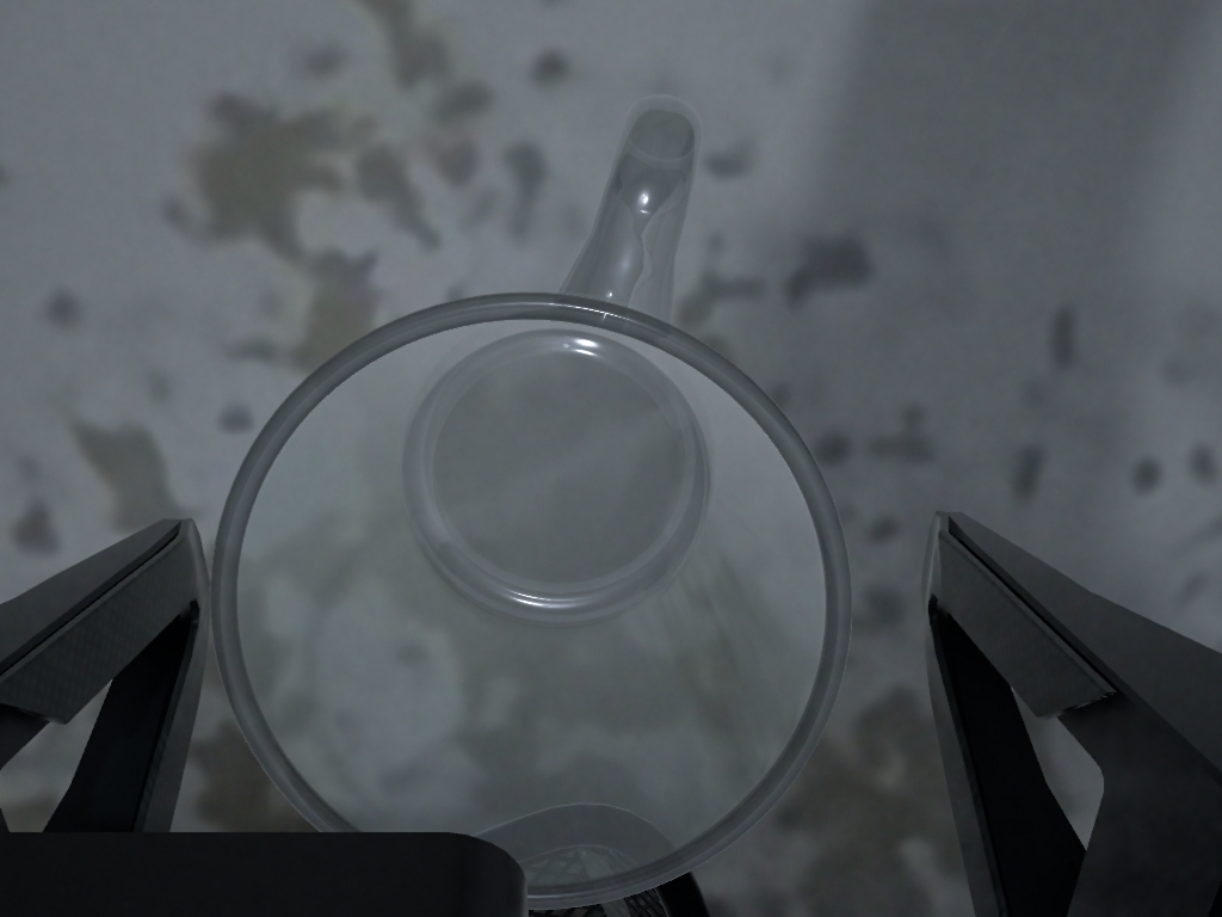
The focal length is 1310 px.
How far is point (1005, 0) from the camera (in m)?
0.22
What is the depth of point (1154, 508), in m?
0.24
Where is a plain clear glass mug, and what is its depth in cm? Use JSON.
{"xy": [544, 676], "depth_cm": 20.6}
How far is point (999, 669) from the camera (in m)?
0.14
